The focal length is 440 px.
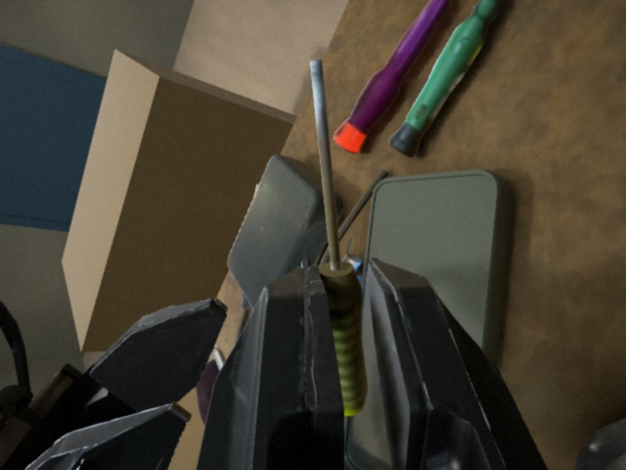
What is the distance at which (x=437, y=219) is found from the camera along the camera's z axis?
0.223 meters

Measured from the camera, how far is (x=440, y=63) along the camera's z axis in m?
0.231

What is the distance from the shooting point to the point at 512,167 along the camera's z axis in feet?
0.692

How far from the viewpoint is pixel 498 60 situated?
0.224 meters

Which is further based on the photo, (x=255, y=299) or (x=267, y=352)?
(x=255, y=299)

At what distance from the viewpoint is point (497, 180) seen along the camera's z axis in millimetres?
200

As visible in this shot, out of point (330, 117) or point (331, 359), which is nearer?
point (331, 359)

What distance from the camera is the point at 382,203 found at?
0.253 m

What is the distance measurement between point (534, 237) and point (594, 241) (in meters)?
0.024

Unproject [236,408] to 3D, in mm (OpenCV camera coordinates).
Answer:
(-11, 25, 64)

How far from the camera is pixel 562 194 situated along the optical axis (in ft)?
0.628

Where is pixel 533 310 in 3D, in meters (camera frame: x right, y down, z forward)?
(0.097, 0.033, 0.195)

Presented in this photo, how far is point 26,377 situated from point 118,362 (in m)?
0.100

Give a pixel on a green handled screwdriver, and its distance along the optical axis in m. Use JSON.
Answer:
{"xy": [458, 63], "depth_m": 0.227}

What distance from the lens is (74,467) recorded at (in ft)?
0.331

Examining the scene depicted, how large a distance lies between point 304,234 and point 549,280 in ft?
0.484

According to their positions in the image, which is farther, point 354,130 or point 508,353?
point 354,130

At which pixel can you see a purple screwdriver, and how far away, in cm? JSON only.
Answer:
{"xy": [370, 103], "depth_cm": 26.7}

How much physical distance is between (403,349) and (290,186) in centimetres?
24.5

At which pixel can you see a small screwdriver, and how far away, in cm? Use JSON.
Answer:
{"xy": [339, 305], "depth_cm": 9.9}
